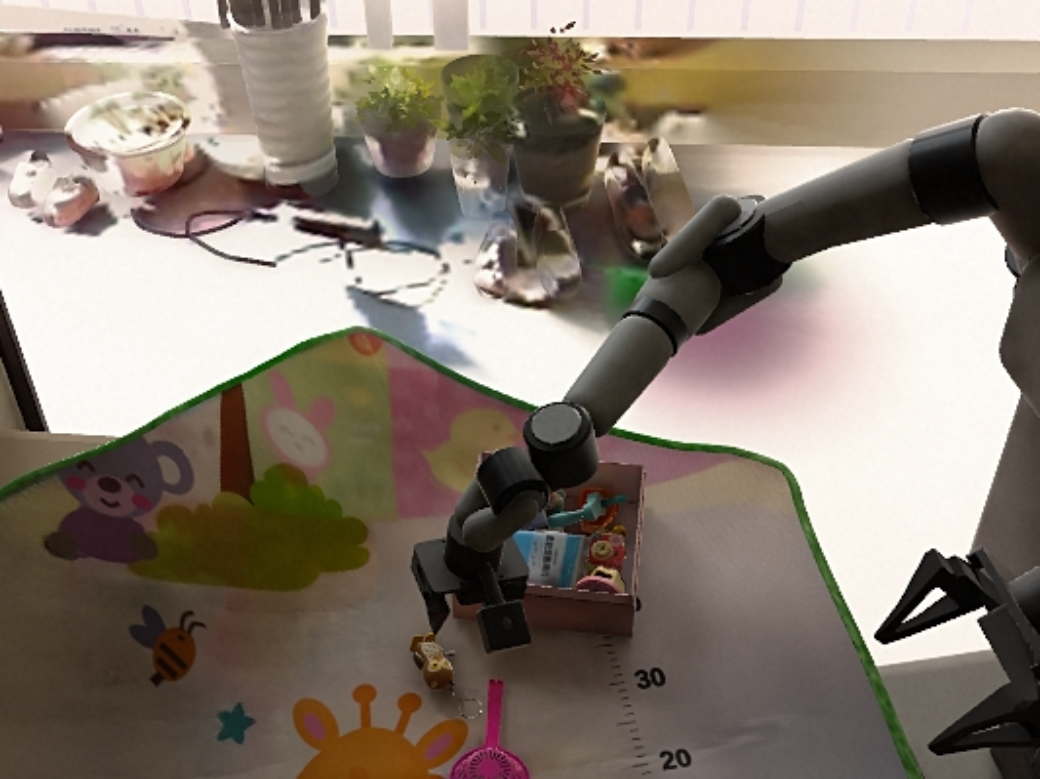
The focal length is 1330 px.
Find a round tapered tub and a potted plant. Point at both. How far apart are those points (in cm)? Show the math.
Round tapered tub: at (149, 159), depth ≈ 309.1 cm
Potted plant: at (562, 137), depth ≈ 282.4 cm
Offset in the image plane ≈ 93.2 cm
Depth offset = 309.1 - 282.4 = 26.7 cm
Distance = √(offset in the image plane² + depth offset²) = √(93.2² + 26.7²) = 96.9 cm
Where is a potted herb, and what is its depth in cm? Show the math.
Location: (393, 116)
Edges: (390, 177), (402, 68)
Apparent size = √((402 - 390)² + (177 - 68)²) = 110 px
Physical size ≈ 25.4 cm
Distance from the camera = focal length · physical size / apparent size = 1330 · 25.4 / 110 = 307.1 cm
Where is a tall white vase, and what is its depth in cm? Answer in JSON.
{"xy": [299, 123], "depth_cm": 298.3}
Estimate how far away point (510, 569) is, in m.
1.303
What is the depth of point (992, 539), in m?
1.315
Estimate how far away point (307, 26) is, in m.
2.827
